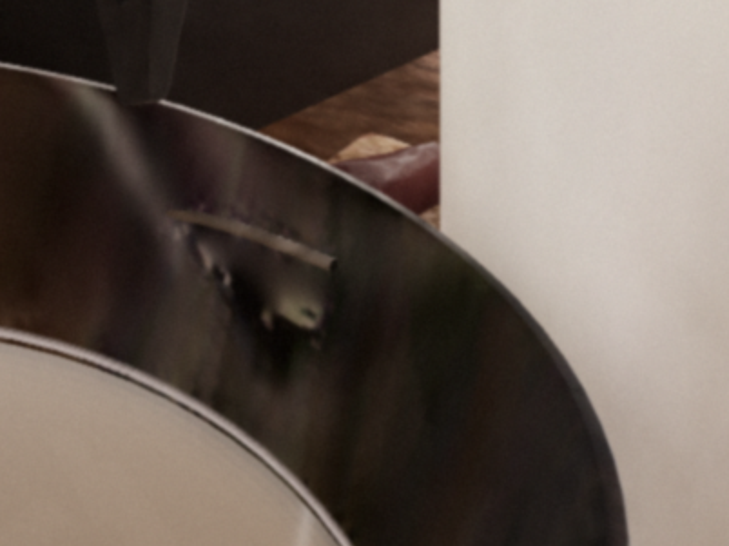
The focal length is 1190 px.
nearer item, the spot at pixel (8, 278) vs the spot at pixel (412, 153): the spot at pixel (8, 278)
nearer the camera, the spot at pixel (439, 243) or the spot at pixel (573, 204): the spot at pixel (573, 204)
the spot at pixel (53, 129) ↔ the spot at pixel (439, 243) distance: 11.0 cm
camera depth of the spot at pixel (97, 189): 30.0 cm
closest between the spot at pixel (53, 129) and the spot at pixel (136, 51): the spot at pixel (136, 51)
